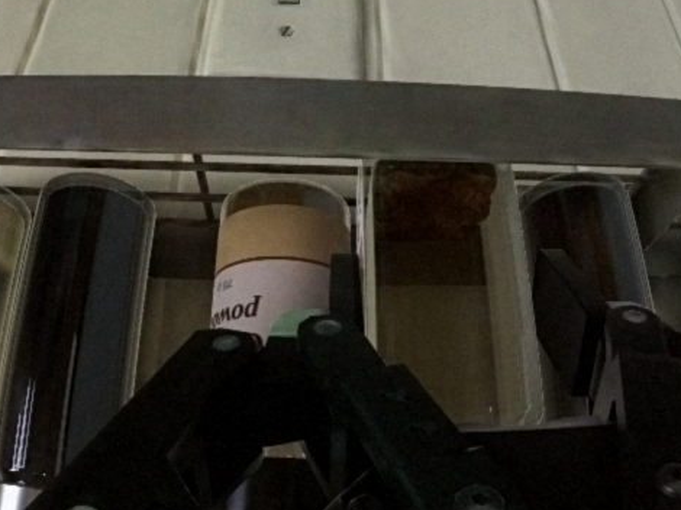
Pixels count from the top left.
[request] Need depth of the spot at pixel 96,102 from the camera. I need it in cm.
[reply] 16.6 cm
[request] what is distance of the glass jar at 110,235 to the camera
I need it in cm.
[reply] 19.3 cm
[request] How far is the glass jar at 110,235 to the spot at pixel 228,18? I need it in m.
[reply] 0.143 m
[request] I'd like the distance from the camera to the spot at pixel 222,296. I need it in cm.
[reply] 19.3 cm
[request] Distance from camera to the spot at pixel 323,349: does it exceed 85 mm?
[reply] Yes
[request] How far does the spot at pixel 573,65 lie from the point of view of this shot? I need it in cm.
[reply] 29.7 cm
